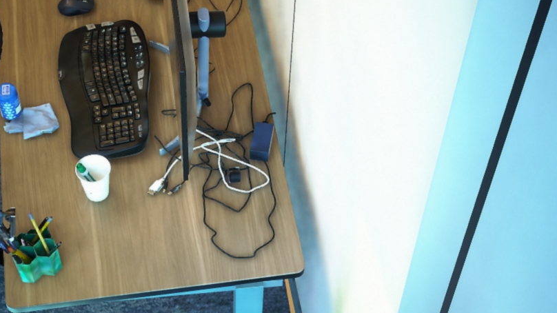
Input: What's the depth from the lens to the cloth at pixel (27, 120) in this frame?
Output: Around 298 centimeters
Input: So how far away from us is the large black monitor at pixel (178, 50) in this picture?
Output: Around 247 centimeters
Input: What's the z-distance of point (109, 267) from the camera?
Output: Around 272 centimeters
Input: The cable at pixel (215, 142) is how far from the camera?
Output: Around 289 centimeters
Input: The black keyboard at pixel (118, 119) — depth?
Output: Around 295 centimeters
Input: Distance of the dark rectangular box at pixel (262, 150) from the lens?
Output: Around 290 centimeters
